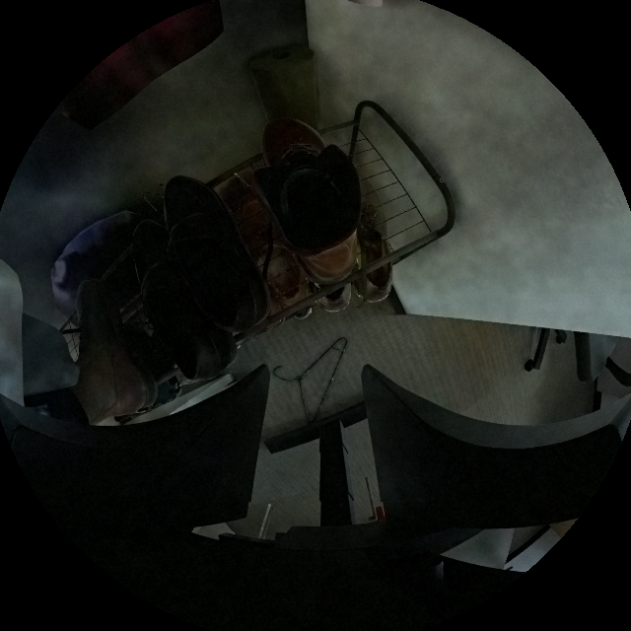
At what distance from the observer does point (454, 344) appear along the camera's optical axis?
33.74 inches

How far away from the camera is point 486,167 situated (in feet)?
0.581

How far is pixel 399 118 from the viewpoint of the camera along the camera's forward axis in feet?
0.840

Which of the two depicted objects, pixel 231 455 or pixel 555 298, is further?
pixel 555 298

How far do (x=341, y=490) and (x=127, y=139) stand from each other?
3.143 feet

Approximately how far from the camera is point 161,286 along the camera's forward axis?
0.247 metres

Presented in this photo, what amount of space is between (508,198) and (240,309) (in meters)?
0.345

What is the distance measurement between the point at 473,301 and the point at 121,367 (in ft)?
2.125

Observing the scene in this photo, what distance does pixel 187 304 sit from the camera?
27.2 centimetres

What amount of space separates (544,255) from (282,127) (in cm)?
38.6

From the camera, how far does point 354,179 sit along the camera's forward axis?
169 mm

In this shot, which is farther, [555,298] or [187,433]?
[555,298]

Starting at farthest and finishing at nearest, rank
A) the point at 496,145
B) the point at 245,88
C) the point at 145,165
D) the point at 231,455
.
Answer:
the point at 145,165
the point at 245,88
the point at 496,145
the point at 231,455

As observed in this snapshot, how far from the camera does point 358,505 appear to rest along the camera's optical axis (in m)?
0.899

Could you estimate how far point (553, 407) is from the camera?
84.1 centimetres

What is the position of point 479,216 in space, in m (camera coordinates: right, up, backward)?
(0.227, 0.137, -0.238)

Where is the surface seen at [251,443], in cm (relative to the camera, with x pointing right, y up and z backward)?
(-2.7, -5.4, -8.4)
